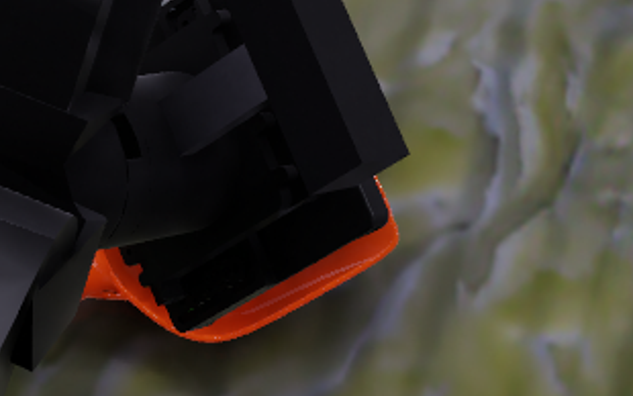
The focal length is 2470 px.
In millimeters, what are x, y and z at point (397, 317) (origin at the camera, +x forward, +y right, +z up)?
(1013, 33, -49)

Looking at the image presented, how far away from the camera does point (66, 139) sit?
75.5 cm

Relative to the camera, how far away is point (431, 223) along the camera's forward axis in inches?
40.14

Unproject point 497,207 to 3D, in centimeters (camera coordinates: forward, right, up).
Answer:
(102.1, 7.4, -0.4)

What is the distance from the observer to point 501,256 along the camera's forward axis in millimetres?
1017

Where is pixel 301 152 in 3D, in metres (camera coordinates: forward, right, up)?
(0.796, -0.005, 0.015)

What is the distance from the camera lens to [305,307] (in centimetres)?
101.3

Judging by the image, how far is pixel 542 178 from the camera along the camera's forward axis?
1023mm

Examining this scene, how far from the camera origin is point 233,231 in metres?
0.86

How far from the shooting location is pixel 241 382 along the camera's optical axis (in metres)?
1.01

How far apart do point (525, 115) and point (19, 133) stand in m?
0.33

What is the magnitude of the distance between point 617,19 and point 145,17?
320 mm

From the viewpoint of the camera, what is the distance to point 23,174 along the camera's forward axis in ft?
2.51

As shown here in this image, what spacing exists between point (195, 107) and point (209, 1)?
55mm

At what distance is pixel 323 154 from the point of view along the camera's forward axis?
0.79 meters

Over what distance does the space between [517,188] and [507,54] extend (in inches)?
2.25
